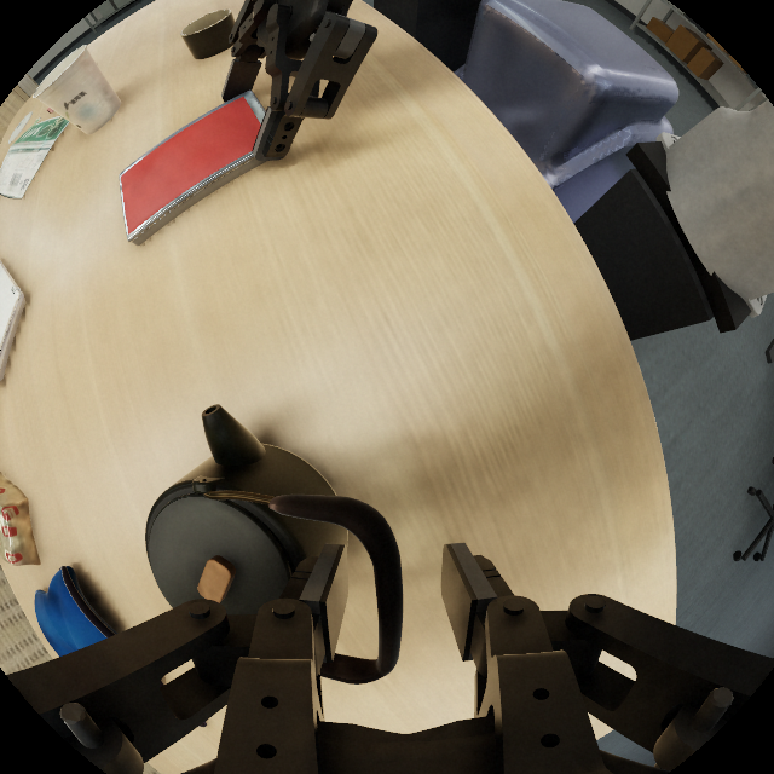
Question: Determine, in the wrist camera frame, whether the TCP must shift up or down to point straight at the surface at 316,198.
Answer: up

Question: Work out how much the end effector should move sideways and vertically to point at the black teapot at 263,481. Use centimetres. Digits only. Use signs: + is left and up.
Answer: 5, 3

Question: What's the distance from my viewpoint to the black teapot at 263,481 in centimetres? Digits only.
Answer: 12

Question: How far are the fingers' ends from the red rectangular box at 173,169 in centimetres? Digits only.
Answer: 27

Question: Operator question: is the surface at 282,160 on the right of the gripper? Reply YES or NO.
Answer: NO

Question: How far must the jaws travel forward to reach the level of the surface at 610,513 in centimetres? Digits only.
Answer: 7

